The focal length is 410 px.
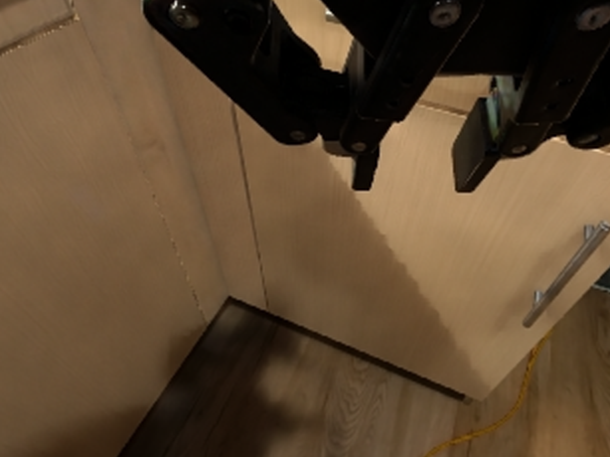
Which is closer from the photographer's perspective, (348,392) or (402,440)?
(402,440)

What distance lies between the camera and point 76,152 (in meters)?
0.441

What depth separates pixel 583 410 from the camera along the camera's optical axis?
2.769 feet

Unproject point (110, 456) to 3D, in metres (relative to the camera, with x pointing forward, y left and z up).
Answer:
(0.714, 0.319, -0.376)

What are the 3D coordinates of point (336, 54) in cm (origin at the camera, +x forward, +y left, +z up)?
(39.1, -3.3, 17.1)

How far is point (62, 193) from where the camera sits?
44.5 cm

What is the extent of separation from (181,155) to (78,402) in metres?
0.368

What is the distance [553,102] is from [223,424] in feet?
2.995

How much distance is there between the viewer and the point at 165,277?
26.57 inches

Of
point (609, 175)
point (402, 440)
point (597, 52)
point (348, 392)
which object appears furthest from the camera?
point (348, 392)

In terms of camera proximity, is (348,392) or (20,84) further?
(348,392)

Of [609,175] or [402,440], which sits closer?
[609,175]

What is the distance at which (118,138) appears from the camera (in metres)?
0.484

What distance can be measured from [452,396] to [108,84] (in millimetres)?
860

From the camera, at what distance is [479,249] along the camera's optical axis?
1.602 ft

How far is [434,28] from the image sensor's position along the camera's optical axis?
0.069 meters

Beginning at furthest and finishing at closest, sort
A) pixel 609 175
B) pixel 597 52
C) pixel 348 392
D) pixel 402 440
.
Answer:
pixel 348 392, pixel 402 440, pixel 609 175, pixel 597 52

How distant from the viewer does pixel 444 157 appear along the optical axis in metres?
0.418

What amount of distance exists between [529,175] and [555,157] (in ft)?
0.101

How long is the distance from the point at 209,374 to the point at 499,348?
24.20 inches

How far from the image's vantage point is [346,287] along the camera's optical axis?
68.8 centimetres

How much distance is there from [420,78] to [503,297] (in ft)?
1.725

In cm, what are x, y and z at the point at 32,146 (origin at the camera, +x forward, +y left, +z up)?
(39.7, 25.2, 7.8)
